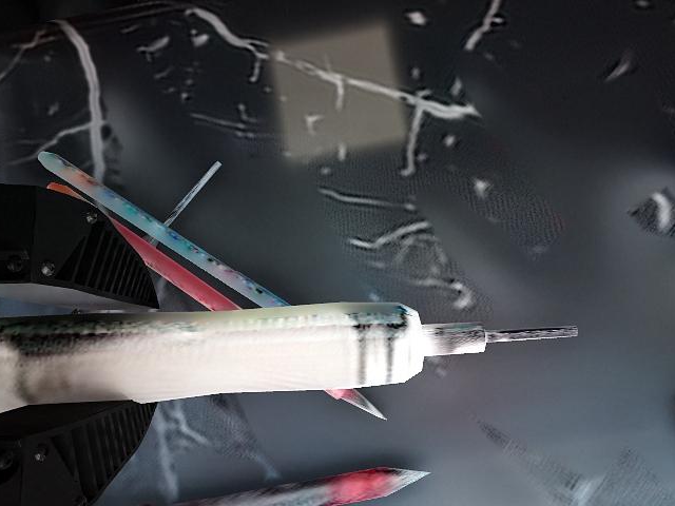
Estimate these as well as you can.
the electric screwdriver located at (50,371) depth value	5.9 inches
the point at (82,461) distance to camera	5.3 inches
depth to the point at (16,210)	4.5 inches
which farther the point at (57,156) or the point at (64,502)	The point at (57,156)
the point at (192,336) depth estimate	6.0 inches
Distance (the point at (16,210), the electric screwdriver located at (50,371))	2.2 inches
the point at (34,477) observed depth	4.5 inches
